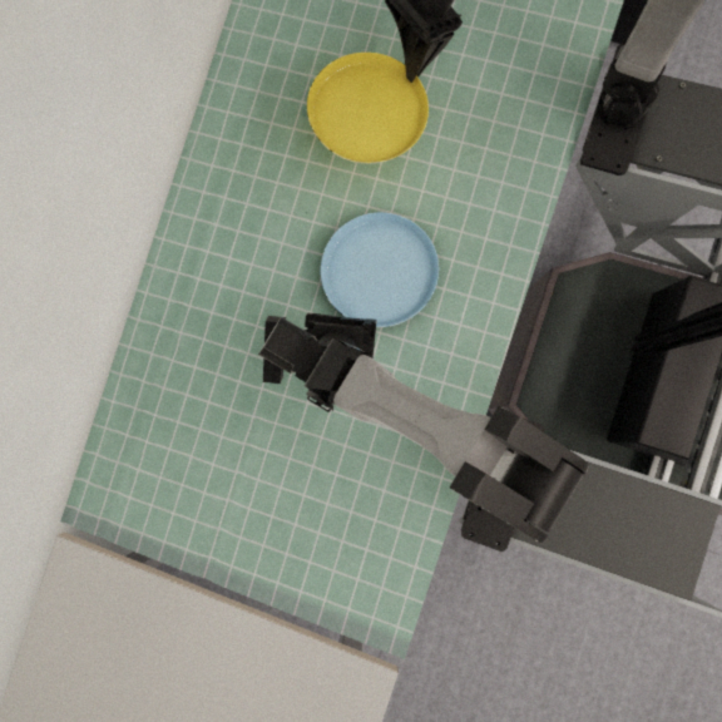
What's the minimum gripper opening that fits around the yellow plate at (345,94)?
18.3 cm
how far away is the light blue plate at (362,251) from the yellow plate at (345,94)
23.9 cm
